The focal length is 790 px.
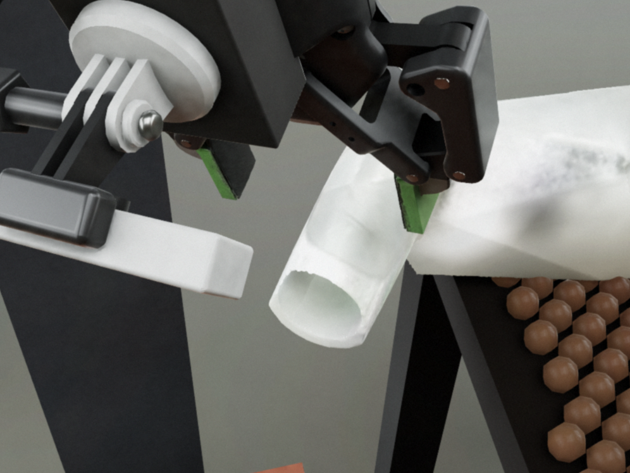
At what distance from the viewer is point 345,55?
0.801 ft

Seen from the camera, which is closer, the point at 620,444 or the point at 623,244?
the point at 620,444

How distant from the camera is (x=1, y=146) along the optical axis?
528mm

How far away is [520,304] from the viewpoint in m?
0.434

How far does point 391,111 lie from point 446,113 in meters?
0.033

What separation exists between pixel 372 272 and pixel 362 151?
0.093m

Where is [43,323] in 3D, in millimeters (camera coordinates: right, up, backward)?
(-221, -71, -643)

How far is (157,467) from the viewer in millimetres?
824

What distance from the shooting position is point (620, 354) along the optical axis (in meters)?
0.406

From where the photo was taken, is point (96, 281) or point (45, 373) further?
point (45, 373)

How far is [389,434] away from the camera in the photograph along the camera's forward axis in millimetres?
737

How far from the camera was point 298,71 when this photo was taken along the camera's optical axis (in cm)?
23.0

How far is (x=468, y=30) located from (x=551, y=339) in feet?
0.744

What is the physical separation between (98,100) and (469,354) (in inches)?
12.19

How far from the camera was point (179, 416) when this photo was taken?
777 millimetres

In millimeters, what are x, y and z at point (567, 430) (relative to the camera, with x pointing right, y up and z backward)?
(120, -92, -369)

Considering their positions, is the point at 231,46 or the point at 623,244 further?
the point at 623,244

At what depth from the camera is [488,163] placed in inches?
15.83

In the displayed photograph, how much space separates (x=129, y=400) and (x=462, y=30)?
58.8cm

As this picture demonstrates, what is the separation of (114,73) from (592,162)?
283 mm

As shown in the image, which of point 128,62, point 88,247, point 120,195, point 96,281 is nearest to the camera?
point 88,247

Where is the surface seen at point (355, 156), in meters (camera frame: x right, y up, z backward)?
(0.021, 0.041, -0.404)

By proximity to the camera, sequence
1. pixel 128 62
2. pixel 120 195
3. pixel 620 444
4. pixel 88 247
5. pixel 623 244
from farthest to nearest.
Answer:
pixel 120 195
pixel 623 244
pixel 620 444
pixel 128 62
pixel 88 247
